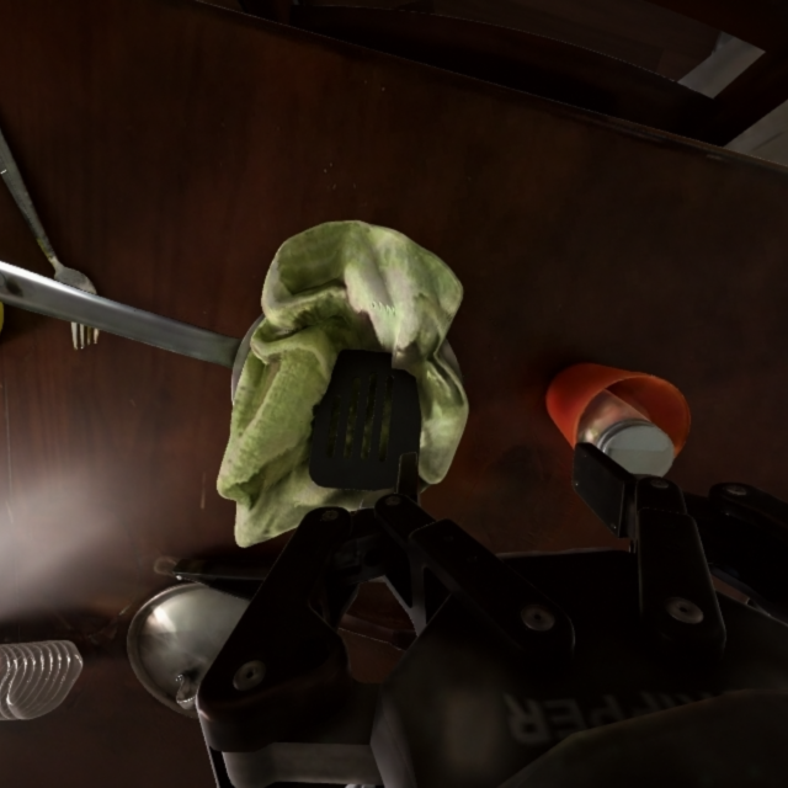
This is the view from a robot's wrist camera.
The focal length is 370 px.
Operator: Does the steel pot at pixel (185,341) appear on the left or right relative to the tool tip? Use a full sentence.
Robot: The side of the gripper that the steel pot at pixel (185,341) is on is the left.
Operator: Does the surface at (385,100) appear on the left or right relative to the tool tip? Use a full sentence.
Robot: The side of the gripper that the surface at (385,100) is on is the left.
Operator: Does the surface at (59,532) appear on the left or right relative to the tool tip? Use a full sentence.
Robot: The side of the gripper that the surface at (59,532) is on is the left.
